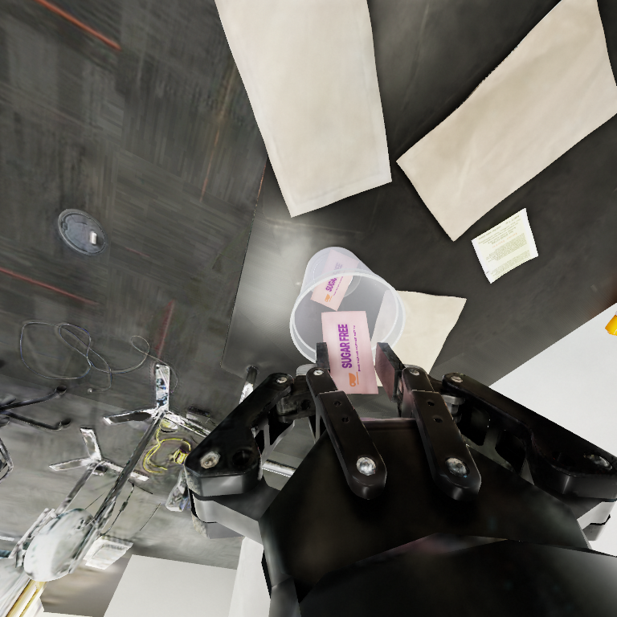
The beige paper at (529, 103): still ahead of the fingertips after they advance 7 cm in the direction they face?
yes
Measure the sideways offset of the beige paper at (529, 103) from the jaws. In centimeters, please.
right: 16.2 cm
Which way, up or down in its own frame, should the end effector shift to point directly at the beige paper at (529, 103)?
up
